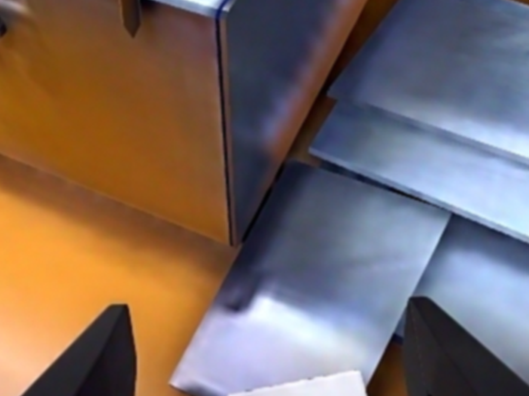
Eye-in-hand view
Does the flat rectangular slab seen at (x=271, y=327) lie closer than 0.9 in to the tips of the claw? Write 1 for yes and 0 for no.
0

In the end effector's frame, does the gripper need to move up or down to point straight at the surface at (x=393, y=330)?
Down.

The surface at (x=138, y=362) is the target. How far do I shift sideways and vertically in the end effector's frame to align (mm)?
27 mm left / 35 mm down.

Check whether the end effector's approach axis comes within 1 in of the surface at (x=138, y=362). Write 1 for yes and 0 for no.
0

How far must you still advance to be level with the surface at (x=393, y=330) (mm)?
24 mm.

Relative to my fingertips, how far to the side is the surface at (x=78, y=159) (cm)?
4.3 cm left.

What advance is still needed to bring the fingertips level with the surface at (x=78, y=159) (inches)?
2.1 in.

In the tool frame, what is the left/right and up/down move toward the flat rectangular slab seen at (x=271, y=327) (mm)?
2 mm right / 26 mm down.

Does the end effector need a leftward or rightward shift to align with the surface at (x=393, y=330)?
Right.

